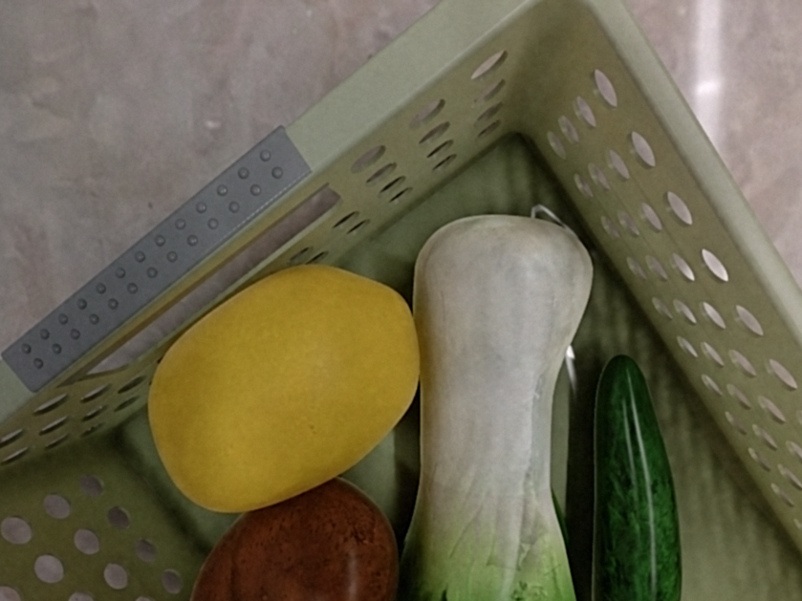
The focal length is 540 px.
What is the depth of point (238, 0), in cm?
18.0
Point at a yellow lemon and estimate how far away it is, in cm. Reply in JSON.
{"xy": [280, 418], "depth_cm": 12.8}
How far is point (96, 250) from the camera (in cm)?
19.9
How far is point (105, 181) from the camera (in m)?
0.194
